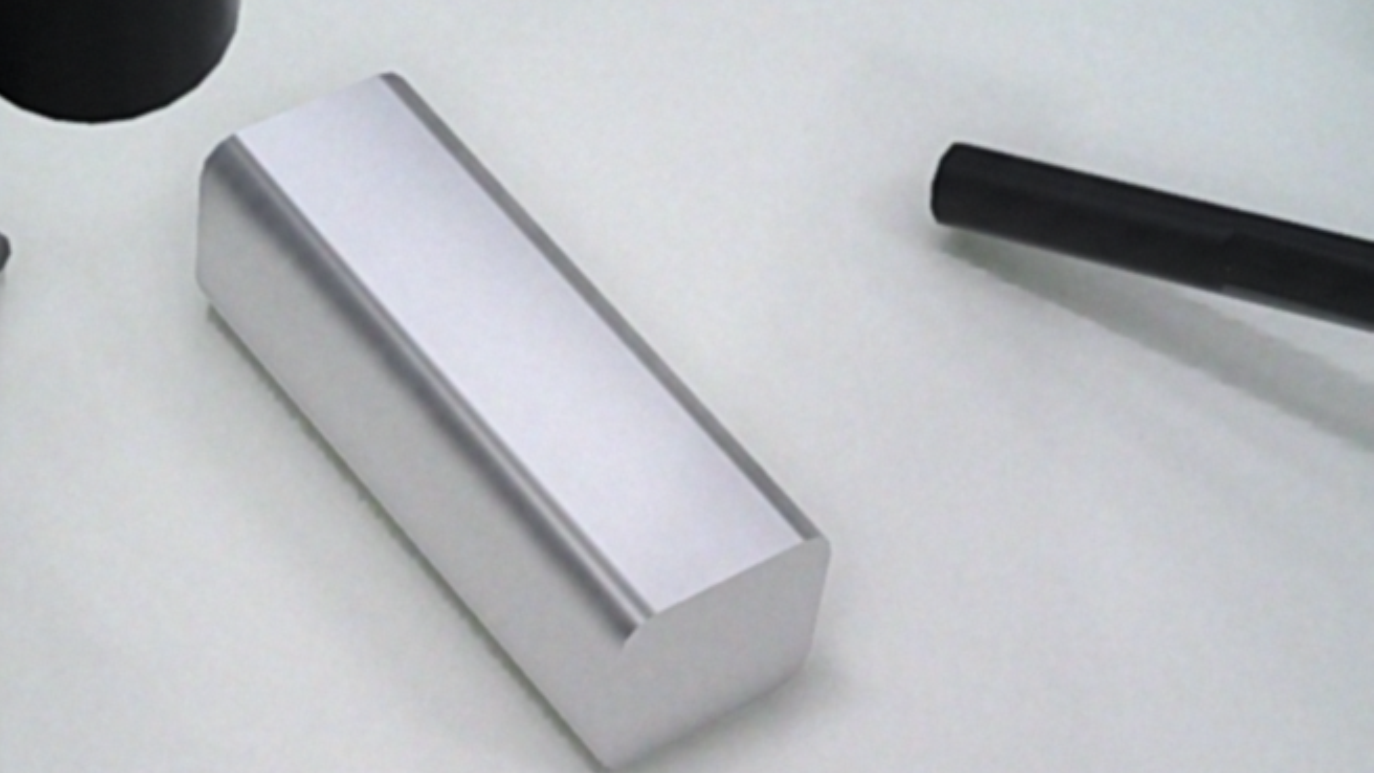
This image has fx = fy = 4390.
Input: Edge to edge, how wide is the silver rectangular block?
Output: Roughly 2.9 centimeters
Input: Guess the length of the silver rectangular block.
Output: Roughly 7.4 centimeters
